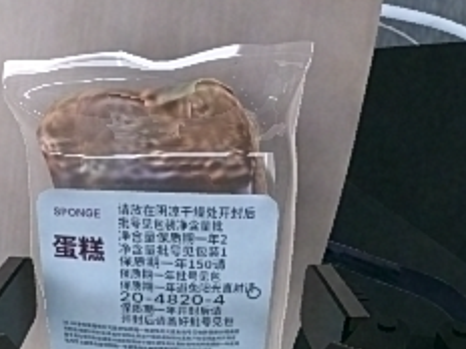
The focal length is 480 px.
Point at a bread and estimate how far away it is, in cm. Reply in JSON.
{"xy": [153, 285], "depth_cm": 13.1}
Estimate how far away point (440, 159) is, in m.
0.301
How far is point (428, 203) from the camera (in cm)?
30.6
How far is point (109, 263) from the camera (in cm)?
13.1
